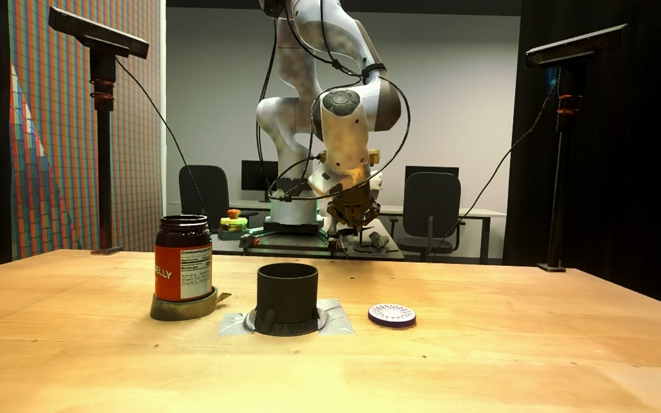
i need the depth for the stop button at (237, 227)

Roughly 43.4 in from the viewpoint.

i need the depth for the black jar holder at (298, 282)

Roughly 17.1 in from the viewpoint.

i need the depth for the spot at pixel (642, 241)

Roughly 27.8 in from the viewpoint.

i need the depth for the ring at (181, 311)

Roughly 18.0 in from the viewpoint.

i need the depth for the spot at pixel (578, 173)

Roughly 35.0 in from the viewpoint.

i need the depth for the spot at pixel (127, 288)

Roughly 22.7 in from the viewpoint.

